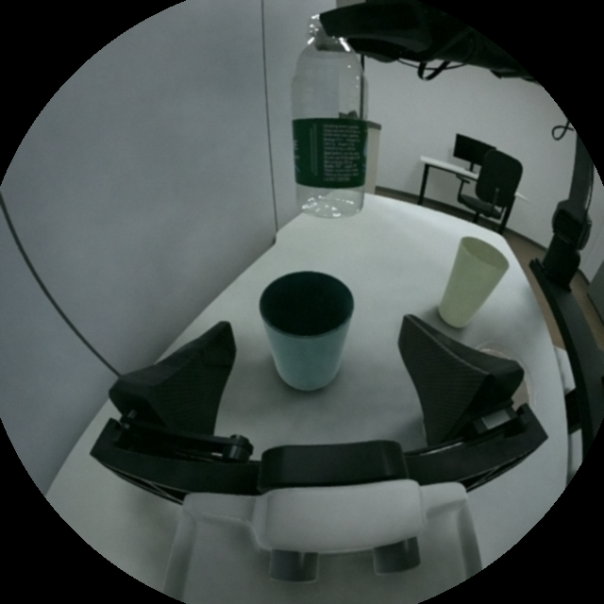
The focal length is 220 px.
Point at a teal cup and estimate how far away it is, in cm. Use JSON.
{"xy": [297, 323], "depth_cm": 23.4}
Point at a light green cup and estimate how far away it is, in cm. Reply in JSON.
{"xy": [462, 286], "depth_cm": 22.2}
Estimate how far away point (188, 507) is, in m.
0.026
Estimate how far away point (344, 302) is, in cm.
18.3
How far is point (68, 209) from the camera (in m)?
0.109
